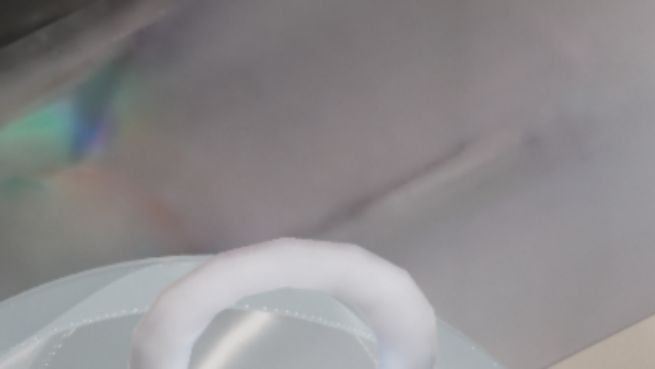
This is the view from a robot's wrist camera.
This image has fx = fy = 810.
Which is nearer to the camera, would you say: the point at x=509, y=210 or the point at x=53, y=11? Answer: point at x=53, y=11
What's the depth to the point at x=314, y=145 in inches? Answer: 10.8
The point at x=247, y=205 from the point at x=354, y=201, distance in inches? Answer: 1.4
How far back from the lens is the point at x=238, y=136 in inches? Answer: 10.7
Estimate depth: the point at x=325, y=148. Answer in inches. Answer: 10.8
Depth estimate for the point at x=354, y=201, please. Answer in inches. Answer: 10.9
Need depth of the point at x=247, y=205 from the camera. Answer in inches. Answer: 10.7
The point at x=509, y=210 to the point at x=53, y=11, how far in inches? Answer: 6.4
